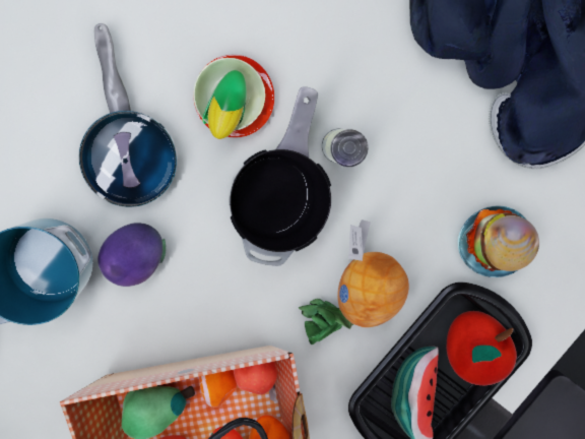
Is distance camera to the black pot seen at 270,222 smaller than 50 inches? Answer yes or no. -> yes
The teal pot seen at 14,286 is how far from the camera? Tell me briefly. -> The depth is 26 inches.
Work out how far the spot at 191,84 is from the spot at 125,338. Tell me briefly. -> Just about 13 inches.
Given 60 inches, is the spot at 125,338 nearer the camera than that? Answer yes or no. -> yes
